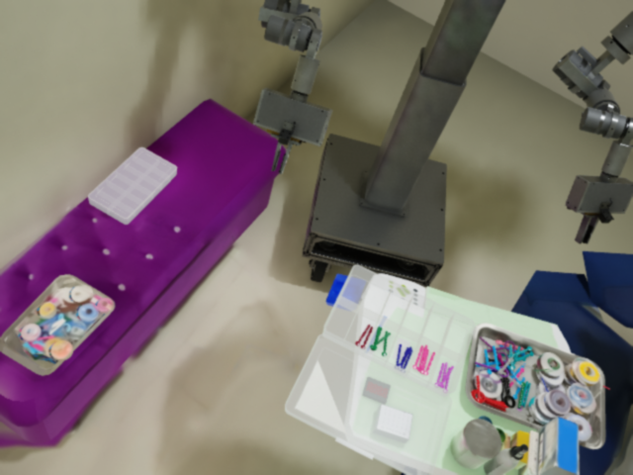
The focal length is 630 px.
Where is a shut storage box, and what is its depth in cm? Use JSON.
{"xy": [135, 191], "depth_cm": 221.2}
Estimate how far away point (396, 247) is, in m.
2.322
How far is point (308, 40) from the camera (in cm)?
136.7
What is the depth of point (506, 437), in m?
1.271
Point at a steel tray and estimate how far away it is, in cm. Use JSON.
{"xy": [502, 334], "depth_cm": 141.4}
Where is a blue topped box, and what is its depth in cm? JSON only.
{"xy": [554, 440], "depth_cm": 119.9}
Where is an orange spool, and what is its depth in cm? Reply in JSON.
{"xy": [57, 348], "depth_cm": 181.4}
